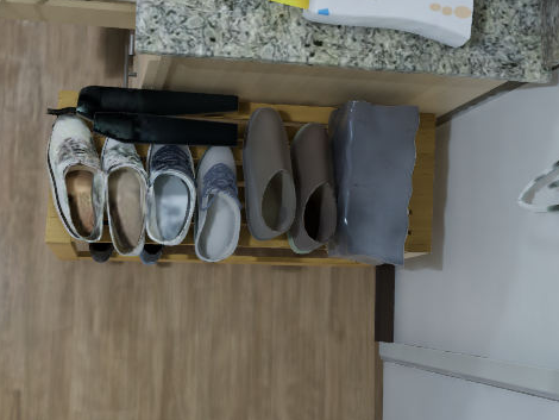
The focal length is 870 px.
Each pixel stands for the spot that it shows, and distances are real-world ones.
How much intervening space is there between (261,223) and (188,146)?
21.9 cm

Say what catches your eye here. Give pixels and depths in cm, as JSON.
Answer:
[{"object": "pale shoe", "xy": [118, 165], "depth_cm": 150.3}, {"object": "grey box", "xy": [383, 181], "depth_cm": 150.4}, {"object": "brown boot", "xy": [277, 208], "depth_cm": 160.4}]

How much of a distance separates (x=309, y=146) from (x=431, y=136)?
0.282 m

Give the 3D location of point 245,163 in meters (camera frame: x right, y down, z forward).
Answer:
(-0.062, -0.085, 1.597)

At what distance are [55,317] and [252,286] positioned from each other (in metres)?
0.455

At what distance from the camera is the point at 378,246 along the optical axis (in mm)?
1496

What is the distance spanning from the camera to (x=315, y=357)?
2072mm

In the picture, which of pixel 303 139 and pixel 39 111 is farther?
pixel 39 111

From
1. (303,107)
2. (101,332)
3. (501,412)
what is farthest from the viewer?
(101,332)

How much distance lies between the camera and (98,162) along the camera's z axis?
1.511m

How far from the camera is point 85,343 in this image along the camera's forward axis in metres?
1.966

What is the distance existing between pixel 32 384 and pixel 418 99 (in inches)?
41.19

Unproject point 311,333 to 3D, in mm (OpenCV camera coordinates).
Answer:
(74, 290, 2075)

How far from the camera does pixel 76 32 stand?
2.026 metres

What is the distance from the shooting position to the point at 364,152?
1.504 meters

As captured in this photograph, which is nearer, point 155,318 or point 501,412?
point 501,412

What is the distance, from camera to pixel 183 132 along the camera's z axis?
1.513m

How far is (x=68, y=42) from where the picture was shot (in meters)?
2.019
